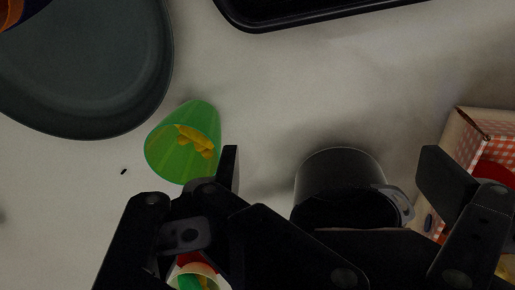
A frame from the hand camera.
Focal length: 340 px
Point (410, 148) sits 276 mm from the gripper's fingertips.
The depth of point (135, 54) is 364 mm.
Lining the jaws up with point (135, 54) requires a translation of 169 mm to the left and 10 mm up.
The lateral correction needed for point (257, 78) is to the left.
Along the tool axis, point (257, 78) sits beyond the tool tip by 212 mm.
